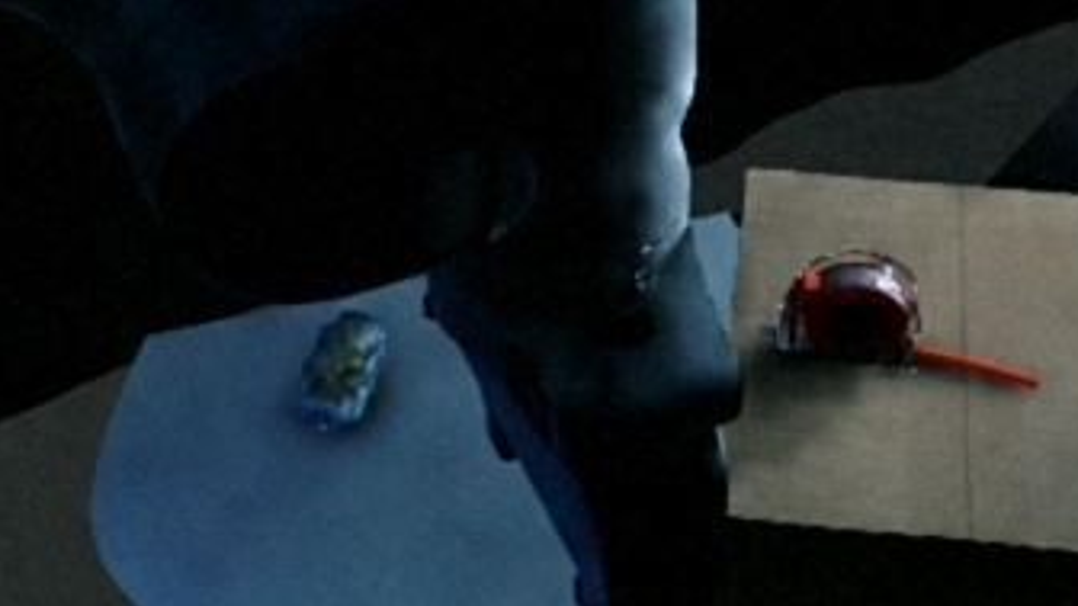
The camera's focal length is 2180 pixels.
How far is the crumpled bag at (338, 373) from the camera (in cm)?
130.8
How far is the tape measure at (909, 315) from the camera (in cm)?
112.4
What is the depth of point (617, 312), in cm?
69.4
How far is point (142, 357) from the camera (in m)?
1.351
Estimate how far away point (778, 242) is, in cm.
122.7
